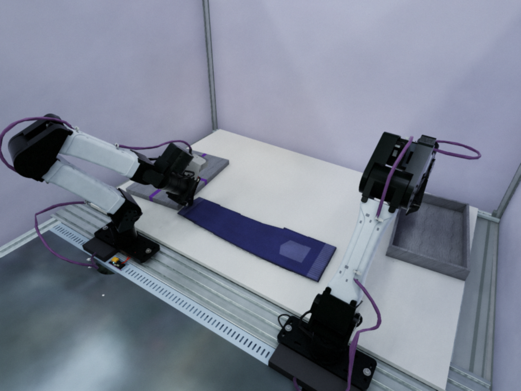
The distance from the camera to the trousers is 104.0 cm.
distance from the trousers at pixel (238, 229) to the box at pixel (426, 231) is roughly 57.7 cm
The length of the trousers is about 49.2 cm.
